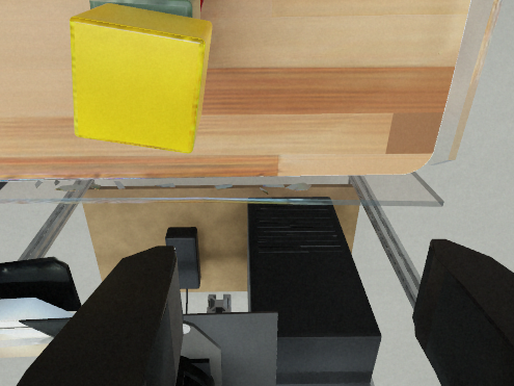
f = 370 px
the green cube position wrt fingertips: left 2.8 cm, up 5.7 cm, forward 4.4 cm
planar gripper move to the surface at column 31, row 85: left 14.6 cm, up 0.5 cm
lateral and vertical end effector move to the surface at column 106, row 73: left 4.4 cm, up 4.3 cm
